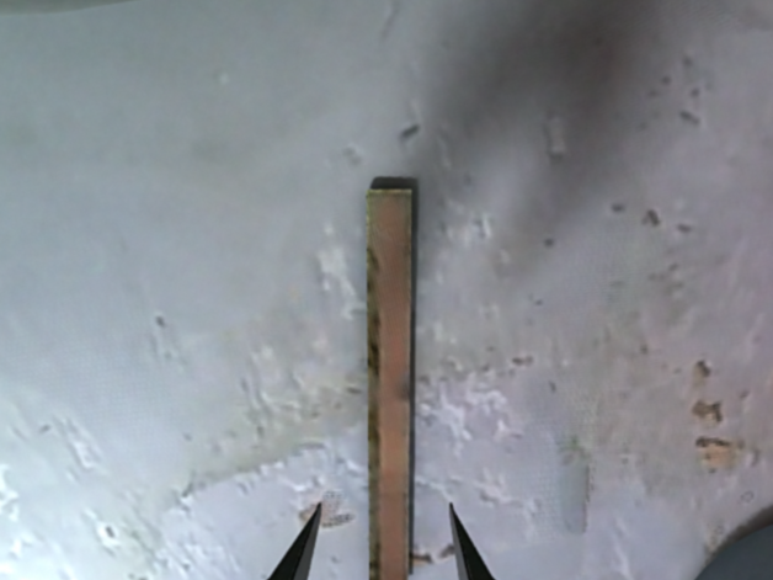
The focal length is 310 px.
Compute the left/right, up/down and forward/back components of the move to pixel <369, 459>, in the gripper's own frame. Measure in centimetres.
left by 1.1 centimeters, then down by 3.0 centimeters, then forward by 6.0 centimeters
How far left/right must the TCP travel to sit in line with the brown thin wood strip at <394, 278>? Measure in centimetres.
right by 0.3 centimeters
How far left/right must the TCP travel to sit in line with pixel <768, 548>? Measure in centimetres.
right by 21.4 centimeters
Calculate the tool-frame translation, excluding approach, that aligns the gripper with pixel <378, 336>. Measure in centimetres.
left by 0.6 centimeters, then up by 4.2 centimeters
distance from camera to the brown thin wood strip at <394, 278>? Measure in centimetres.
around 15.6 centimeters
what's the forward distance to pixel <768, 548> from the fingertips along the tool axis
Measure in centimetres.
around 6.0 centimeters
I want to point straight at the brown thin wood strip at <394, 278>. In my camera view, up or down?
up
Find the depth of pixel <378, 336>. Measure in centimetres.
around 16.1 centimeters
